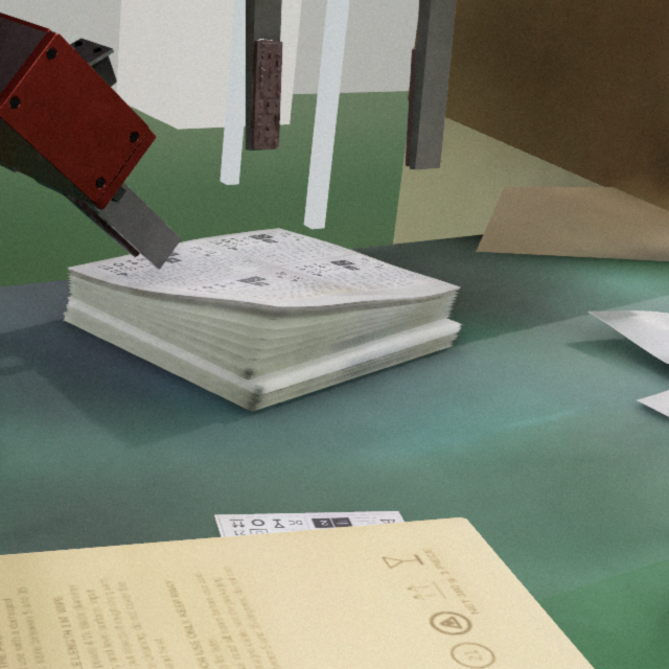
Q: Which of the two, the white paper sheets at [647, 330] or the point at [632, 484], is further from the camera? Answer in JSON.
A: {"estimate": "white paper sheets at [647, 330]"}
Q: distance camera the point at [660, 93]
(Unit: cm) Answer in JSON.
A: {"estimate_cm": 114.8}
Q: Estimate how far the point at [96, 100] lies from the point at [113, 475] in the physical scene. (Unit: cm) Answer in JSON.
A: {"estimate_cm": 16.4}
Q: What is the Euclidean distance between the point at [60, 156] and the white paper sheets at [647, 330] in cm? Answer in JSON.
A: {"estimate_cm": 39.4}
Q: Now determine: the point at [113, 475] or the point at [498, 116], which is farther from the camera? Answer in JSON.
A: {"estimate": "point at [498, 116]"}
